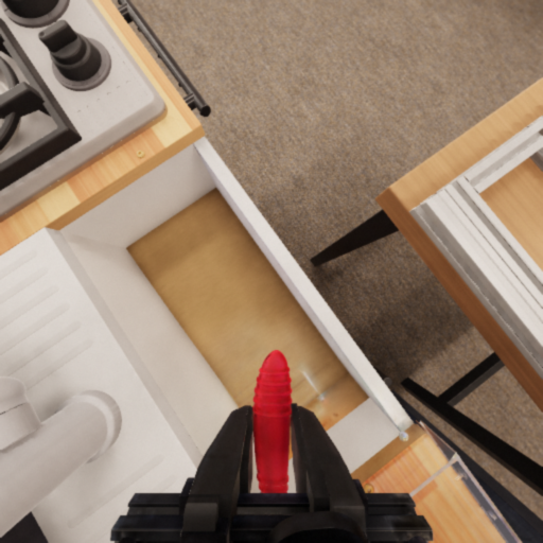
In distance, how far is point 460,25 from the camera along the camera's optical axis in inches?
30.40

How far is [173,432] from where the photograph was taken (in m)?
0.145

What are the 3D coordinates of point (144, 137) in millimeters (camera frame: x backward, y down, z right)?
(-165, -120, -114)

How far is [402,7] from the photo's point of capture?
2.554 ft

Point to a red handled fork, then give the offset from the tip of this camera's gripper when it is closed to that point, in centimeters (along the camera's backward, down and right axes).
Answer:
[272, 421], offset (0.7, -0.8, 0.0)

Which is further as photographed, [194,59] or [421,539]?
[194,59]

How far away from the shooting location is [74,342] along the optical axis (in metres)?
0.150

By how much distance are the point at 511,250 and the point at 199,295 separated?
0.314 meters

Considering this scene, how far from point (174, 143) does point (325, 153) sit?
0.726 m

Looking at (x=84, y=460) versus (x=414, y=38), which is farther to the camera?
(x=414, y=38)

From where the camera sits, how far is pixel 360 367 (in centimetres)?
16.0

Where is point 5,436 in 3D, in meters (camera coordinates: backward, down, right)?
(-0.100, 0.090, -0.145)

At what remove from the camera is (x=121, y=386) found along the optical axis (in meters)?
0.147

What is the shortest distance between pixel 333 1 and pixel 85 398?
145.7cm

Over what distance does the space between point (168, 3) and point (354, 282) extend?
1.397 metres

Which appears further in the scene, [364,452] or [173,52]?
[173,52]

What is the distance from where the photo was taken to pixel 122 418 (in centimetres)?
14.6

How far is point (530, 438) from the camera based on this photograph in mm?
642

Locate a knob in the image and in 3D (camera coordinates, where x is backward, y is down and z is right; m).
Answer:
(80, 66), at (-0.146, -0.164, -0.153)
